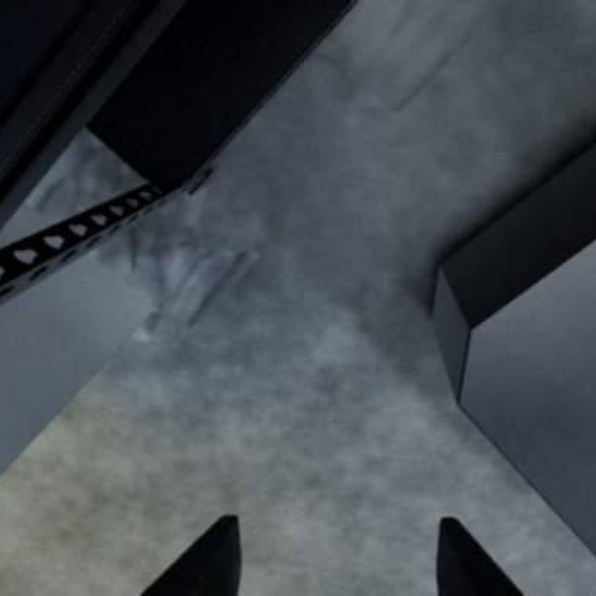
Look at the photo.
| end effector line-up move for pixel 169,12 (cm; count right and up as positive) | (-6, +11) |
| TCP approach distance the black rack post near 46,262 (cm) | 25 |
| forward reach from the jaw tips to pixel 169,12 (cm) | 14 |
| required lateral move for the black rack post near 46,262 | left |
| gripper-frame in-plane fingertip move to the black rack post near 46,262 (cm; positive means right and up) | (-20, -2) |
